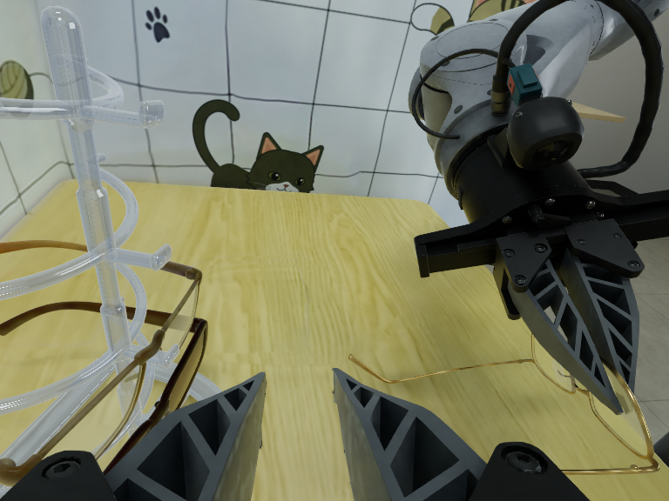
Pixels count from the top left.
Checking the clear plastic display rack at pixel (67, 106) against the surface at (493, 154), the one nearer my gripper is the clear plastic display rack at pixel (67, 106).
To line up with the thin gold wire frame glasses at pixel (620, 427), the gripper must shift right.
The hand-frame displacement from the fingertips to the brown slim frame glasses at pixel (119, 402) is 0.082 m to the left, 0.029 m down and 0.049 m forward.
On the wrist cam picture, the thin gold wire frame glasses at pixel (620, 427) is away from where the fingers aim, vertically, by 0.037 m down.
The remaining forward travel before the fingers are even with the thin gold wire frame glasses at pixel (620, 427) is 0.036 m.
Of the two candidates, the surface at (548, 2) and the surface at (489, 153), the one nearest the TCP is the surface at (489, 153).
